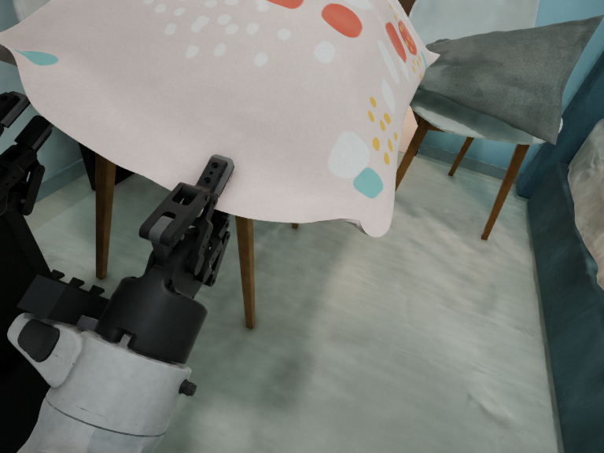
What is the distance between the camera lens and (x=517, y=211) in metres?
1.378

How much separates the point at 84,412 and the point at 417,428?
68.2cm

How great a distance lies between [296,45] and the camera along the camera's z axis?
0.352m

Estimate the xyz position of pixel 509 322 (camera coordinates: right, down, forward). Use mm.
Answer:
(554, 257, 964)

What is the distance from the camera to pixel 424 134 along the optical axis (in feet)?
3.218

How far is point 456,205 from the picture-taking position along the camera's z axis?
1349 mm

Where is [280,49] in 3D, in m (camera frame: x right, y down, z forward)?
(-0.021, -0.172, 0.349)

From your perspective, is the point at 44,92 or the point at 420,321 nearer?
the point at 44,92

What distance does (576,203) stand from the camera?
1052 millimetres

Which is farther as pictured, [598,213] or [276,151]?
[598,213]

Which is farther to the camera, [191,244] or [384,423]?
[384,423]

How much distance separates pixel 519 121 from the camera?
82.9cm

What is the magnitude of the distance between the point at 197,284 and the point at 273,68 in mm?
215

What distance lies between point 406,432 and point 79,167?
116.8cm

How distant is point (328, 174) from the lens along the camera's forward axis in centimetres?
33.9

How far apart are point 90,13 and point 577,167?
4.413 ft

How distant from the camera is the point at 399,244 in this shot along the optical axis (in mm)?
1136
